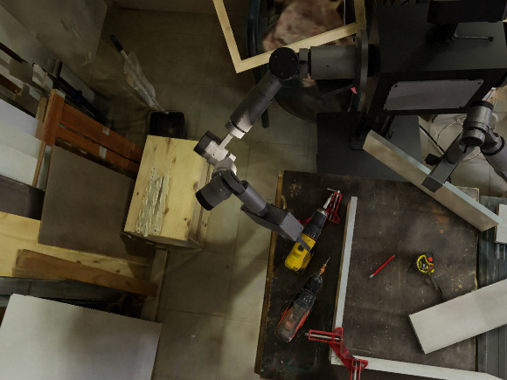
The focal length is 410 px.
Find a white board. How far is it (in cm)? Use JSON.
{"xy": [445, 317], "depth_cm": 127.2}
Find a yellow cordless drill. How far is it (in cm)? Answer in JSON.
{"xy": [298, 257], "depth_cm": 115.5}
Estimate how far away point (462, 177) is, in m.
2.293
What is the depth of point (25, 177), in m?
1.630
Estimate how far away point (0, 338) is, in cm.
132.0
